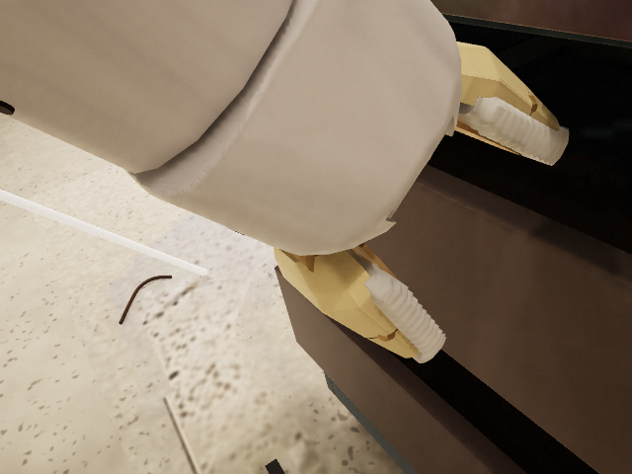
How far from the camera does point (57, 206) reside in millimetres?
1556

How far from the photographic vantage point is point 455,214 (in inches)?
11.35

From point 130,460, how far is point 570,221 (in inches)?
28.06

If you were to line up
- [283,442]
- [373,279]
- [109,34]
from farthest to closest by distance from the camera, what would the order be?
1. [283,442]
2. [373,279]
3. [109,34]

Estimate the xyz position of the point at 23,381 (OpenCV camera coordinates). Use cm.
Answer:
(-54.6, 27.0, 98.6)

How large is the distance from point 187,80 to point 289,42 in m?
0.02

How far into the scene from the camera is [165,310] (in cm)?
107.6

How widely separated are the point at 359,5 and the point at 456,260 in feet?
0.74

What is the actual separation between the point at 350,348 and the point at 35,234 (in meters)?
1.21

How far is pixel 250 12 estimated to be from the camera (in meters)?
0.10

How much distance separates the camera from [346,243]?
129 mm

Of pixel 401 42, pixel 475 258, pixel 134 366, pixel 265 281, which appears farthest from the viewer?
pixel 265 281

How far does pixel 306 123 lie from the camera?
10.6cm

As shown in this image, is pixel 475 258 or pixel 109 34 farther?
pixel 475 258

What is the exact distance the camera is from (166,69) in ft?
0.31

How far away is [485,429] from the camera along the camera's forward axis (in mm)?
549

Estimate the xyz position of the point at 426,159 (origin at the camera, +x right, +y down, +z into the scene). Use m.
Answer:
(0.026, -0.018, 0.121)

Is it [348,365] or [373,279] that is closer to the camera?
[373,279]

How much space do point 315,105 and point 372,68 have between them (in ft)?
0.05

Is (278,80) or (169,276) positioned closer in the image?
(278,80)

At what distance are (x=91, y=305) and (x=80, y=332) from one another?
80 millimetres

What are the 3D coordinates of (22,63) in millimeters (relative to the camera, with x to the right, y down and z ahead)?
(-49, -29, 87)

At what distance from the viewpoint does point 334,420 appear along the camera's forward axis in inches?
31.12
